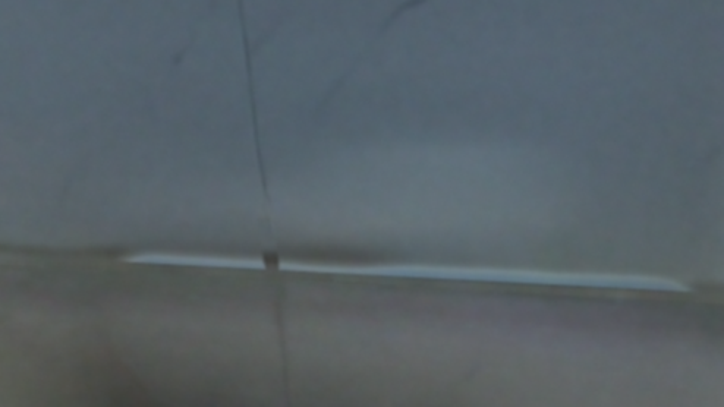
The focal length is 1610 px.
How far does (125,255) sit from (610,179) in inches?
11.35

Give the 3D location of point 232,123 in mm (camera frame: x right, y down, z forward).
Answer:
(-71, -44, 878)

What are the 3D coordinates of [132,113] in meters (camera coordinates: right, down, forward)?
(-0.127, -0.050, 0.883)

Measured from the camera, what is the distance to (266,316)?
96.5cm

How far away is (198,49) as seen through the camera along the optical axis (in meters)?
0.850

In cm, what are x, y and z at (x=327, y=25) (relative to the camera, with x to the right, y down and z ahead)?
(-1.8, -9.2, 82.9)

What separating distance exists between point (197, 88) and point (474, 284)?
19.6cm

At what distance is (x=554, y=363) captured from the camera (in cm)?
95.3

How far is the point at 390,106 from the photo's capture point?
0.855 m

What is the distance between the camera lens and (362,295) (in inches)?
37.10

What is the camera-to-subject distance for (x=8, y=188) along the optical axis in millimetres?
932

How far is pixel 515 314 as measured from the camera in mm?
934

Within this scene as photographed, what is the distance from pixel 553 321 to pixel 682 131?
151 millimetres

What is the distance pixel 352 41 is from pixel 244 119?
82 millimetres

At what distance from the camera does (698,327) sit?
0.920m

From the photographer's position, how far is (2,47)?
0.868m
